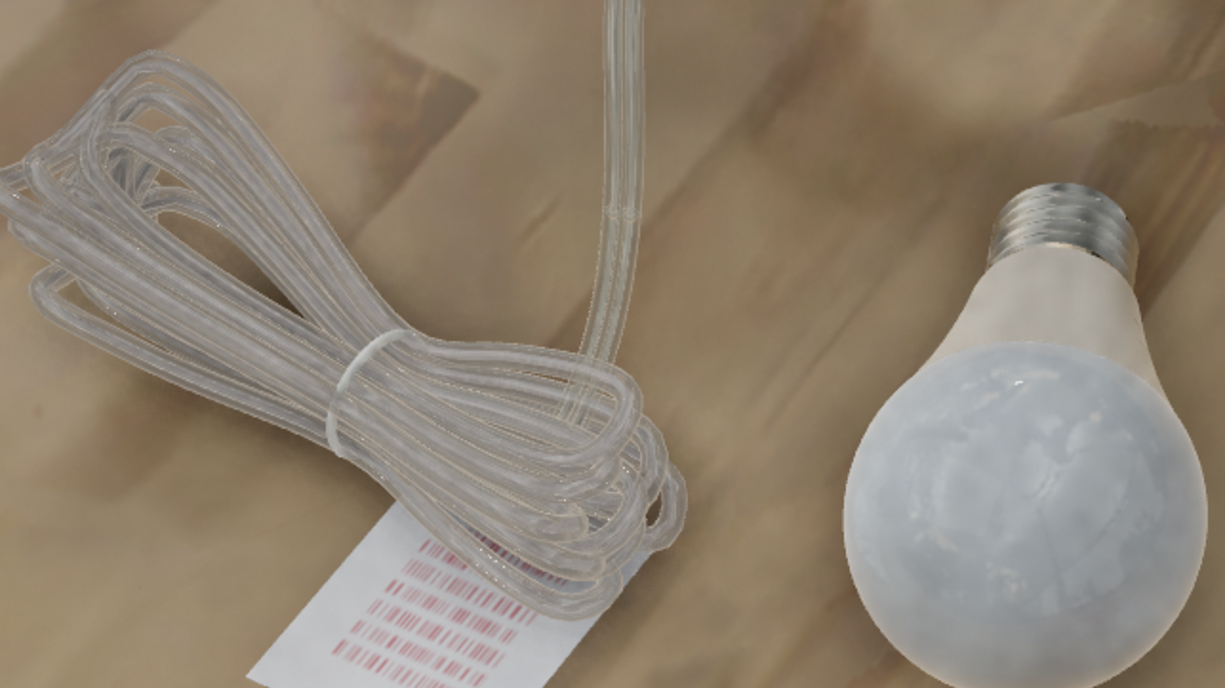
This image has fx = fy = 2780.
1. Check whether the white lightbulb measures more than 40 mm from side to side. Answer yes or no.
yes
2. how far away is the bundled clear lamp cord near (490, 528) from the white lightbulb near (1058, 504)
roughly 100 mm
